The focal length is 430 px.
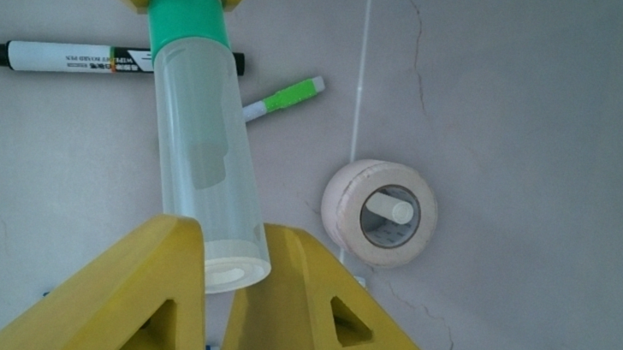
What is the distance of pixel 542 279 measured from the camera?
378 mm

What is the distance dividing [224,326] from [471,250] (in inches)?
7.88

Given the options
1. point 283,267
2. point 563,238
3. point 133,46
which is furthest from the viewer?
point 563,238

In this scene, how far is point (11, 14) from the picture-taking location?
0.243 m

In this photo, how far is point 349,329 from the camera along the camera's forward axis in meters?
0.063

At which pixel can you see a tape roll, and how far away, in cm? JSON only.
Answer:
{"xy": [376, 246], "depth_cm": 28.8}

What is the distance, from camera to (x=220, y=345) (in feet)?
0.994

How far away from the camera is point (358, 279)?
0.325 metres

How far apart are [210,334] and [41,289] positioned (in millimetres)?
117

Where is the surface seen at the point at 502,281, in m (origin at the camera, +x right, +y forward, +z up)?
(0.152, 0.367, -0.086)

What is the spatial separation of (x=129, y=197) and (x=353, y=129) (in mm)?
162

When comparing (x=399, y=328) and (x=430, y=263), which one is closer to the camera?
(x=399, y=328)

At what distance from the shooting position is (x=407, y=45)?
321mm

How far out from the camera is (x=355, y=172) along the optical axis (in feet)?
0.951

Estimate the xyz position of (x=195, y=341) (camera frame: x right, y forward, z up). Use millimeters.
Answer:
(-13, 45, -18)

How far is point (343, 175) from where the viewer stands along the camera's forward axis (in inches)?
11.80

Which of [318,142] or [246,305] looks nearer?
[246,305]

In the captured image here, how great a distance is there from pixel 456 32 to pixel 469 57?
0.068 ft

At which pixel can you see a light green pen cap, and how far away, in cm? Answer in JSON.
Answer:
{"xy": [298, 95], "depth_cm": 28.8}
